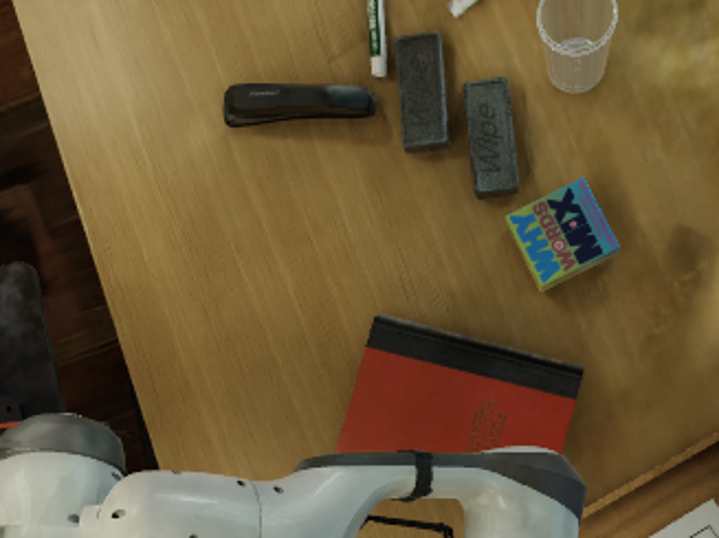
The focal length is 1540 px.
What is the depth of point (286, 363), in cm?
177.0
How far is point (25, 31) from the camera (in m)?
1.861
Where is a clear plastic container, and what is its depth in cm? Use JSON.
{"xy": [572, 60], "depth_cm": 155.4}
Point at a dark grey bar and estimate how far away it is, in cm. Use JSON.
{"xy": [425, 99], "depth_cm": 171.9}
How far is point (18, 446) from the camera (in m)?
1.238
